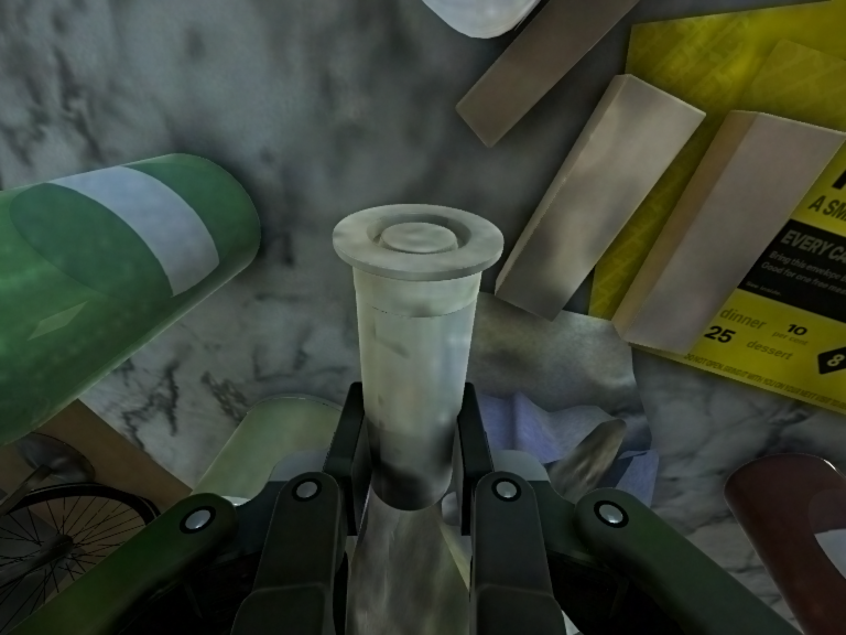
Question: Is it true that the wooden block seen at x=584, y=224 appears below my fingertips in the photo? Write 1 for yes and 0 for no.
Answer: 0

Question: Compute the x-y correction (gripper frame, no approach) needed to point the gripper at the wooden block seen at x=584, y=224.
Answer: right 55mm; up 53mm

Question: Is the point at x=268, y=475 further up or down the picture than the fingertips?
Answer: down

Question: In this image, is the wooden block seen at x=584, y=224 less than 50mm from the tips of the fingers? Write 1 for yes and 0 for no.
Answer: 0

